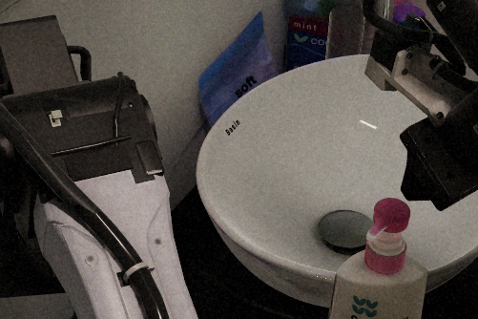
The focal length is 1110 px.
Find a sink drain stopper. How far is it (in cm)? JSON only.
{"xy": [347, 222], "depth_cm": 128.9}
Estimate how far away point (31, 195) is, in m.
0.533
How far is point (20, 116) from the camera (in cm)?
54.4
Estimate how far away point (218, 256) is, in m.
1.270
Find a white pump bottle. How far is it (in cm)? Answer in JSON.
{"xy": [384, 294], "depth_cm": 98.6}
